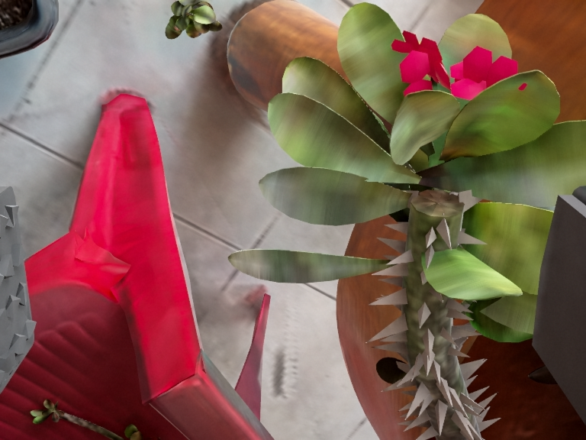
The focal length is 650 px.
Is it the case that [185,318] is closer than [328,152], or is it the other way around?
[328,152]

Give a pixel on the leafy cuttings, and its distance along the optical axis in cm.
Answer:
(57, 414), 72.3 cm

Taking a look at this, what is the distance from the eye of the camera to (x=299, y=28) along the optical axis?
774 mm

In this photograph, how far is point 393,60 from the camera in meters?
0.17

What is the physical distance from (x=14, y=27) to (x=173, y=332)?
399 millimetres

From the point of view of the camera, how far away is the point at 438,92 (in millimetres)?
139

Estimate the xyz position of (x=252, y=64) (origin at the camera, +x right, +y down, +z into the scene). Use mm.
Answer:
(-52, -197, 823)

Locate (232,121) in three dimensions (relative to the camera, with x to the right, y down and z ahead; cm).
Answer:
(-9.5, -15.4, 102.0)

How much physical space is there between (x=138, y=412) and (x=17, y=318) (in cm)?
72.0

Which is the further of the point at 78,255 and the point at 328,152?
the point at 78,255

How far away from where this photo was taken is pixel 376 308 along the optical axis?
32.6 centimetres

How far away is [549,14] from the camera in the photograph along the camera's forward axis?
28.0cm

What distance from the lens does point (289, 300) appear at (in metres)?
1.19

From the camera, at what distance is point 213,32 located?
3.131 ft

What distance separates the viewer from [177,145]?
1.02 metres

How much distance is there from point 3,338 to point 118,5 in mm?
912

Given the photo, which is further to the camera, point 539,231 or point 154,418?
point 154,418

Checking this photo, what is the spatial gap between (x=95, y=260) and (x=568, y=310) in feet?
1.99
